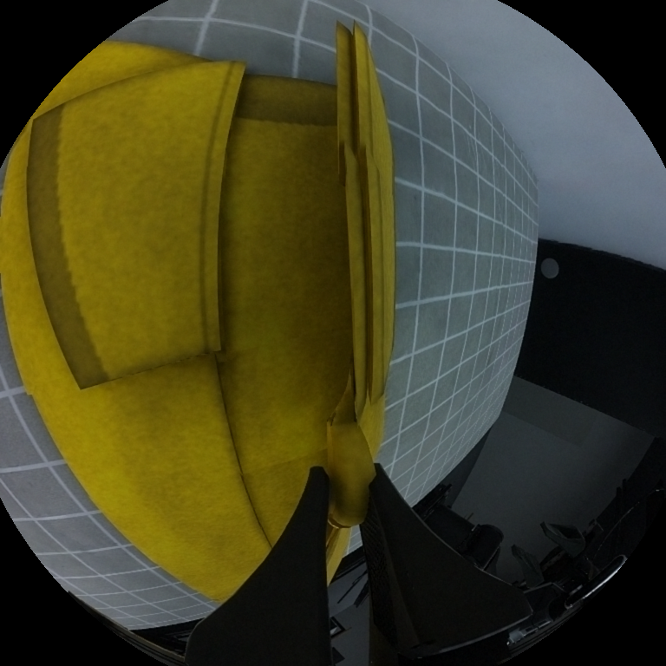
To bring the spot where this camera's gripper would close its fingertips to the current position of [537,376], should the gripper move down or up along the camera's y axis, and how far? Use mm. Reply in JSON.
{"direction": "down", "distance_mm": 233}

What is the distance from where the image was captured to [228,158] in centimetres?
7.3

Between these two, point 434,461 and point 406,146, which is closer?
point 406,146

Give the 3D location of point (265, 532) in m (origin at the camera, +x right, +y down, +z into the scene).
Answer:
(-0.048, 0.143, 0.141)

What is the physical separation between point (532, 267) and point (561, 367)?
4.367 ft

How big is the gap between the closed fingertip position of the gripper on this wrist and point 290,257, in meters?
0.090

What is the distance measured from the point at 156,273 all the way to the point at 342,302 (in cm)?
8.3

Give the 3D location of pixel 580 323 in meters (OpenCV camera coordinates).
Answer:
(1.470, -0.059, 1.013)

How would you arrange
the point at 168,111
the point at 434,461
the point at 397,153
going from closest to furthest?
the point at 168,111 → the point at 397,153 → the point at 434,461

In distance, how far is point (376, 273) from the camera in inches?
2.44

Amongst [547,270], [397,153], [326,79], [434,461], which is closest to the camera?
[326,79]

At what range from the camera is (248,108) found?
0.227ft

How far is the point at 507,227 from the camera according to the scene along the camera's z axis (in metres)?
0.252

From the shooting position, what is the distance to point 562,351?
1.133 meters

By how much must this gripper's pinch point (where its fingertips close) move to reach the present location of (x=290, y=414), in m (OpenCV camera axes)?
(-0.027, -0.014, 0.039)

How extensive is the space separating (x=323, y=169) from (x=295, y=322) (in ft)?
0.230

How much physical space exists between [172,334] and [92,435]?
0.192ft

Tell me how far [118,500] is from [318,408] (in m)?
0.119

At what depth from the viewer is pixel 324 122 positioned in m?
0.089

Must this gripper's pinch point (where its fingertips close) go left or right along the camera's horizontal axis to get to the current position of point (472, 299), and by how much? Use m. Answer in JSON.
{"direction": "right", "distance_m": 0.131}

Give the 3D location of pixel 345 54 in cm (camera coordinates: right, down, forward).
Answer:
(0.3, -7.2, 3.8)

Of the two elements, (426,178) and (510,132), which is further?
(510,132)

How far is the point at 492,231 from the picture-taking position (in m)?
0.223

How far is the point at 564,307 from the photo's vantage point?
1096 millimetres

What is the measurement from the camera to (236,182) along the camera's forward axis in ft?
0.259

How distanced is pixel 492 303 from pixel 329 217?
252 millimetres

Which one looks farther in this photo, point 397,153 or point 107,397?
point 397,153
